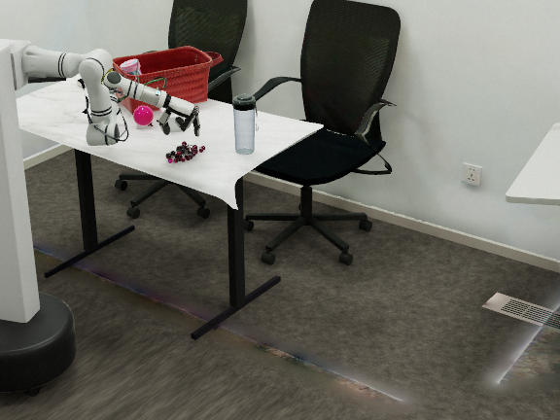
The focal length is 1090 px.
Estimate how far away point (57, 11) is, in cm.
561.2
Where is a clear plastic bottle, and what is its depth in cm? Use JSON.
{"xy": [242, 123], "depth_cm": 386.2}
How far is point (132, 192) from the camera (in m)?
5.41
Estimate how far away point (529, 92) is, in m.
4.32
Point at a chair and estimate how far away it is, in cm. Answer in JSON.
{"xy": [333, 54], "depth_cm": 477.0}
